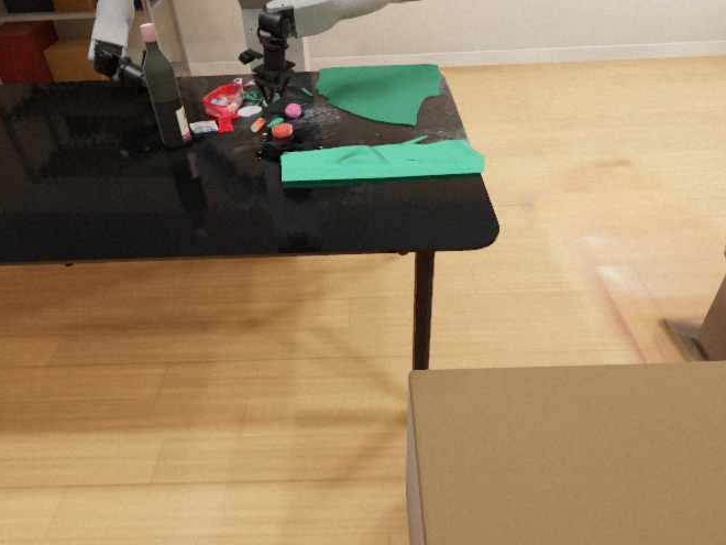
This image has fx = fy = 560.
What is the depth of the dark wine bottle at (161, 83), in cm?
133.3
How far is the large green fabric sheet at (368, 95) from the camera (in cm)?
161.2
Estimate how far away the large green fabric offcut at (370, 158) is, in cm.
131.9
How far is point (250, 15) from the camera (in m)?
1.758
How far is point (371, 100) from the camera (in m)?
1.567
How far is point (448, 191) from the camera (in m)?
1.201
